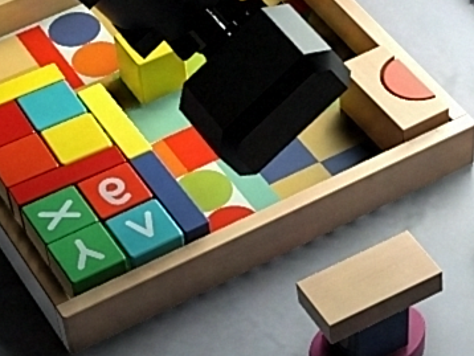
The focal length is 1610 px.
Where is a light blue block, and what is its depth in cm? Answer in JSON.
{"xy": [64, 98], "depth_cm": 84.0}
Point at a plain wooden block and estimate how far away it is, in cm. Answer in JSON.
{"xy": [348, 289], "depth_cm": 71.4}
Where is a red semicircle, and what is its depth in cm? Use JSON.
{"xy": [413, 86], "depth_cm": 83.0}
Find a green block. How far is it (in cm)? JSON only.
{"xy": [76, 257], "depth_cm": 76.7}
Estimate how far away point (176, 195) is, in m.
0.790
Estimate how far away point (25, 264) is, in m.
0.777
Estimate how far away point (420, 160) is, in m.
0.815
